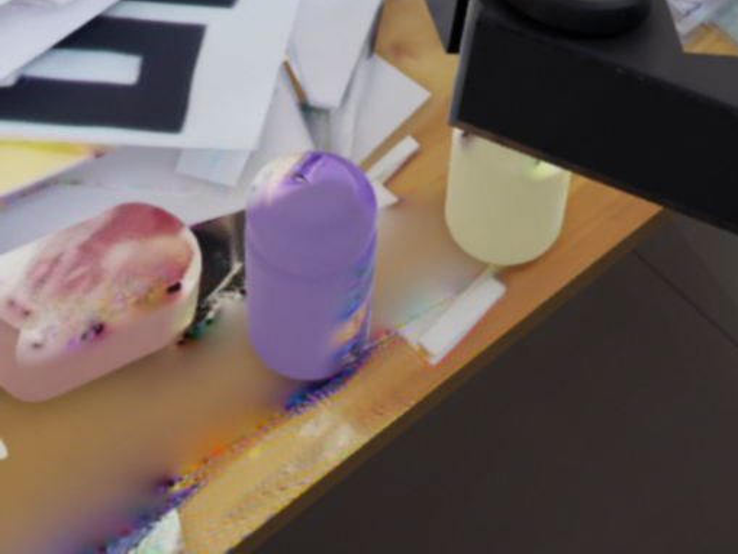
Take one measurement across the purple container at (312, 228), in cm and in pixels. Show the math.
Actual span ≈ 7.6 cm
Edges: (245, 264), (374, 264)
Span in pixels = 374 - 245 = 129 px
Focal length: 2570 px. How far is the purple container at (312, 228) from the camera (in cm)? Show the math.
Depth = focal length · actual span / span in pixels = 2570 · 7.6 / 129 = 151.4 cm
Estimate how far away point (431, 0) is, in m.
1.390
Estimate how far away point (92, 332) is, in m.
1.520
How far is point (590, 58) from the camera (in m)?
1.255
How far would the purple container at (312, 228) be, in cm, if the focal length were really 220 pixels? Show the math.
Depth = focal length · actual span / span in pixels = 220 · 7.6 / 129 = 13.0 cm
